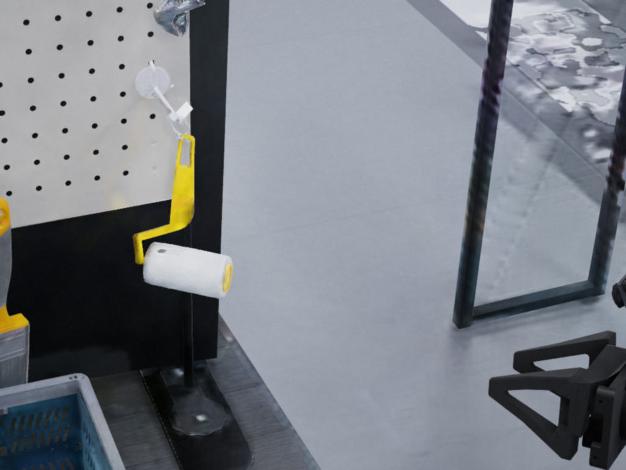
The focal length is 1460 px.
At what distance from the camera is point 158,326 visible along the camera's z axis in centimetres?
162.6

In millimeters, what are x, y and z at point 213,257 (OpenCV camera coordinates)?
(-96, 21, 1407)

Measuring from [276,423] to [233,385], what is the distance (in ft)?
0.269

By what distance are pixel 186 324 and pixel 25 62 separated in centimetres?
37.8

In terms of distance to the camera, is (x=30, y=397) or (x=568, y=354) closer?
(x=568, y=354)

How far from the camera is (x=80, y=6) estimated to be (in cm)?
132.7

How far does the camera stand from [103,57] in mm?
1363

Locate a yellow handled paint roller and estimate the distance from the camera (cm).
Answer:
(203,281), 140.1 cm

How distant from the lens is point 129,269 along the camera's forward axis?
157.2cm

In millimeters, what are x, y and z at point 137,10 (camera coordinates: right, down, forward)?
(-162, -207, 1352)

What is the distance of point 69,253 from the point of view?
153.5cm

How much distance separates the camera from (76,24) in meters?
1.335

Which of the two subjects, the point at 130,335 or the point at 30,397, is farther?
the point at 130,335

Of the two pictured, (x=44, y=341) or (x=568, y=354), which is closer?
(x=568, y=354)

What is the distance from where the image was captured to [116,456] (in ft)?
4.330

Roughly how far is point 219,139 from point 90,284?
0.213 metres

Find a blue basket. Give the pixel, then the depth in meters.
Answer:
(43,400), 1.408 meters

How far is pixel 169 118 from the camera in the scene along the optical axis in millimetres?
1328

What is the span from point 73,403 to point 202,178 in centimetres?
27.7
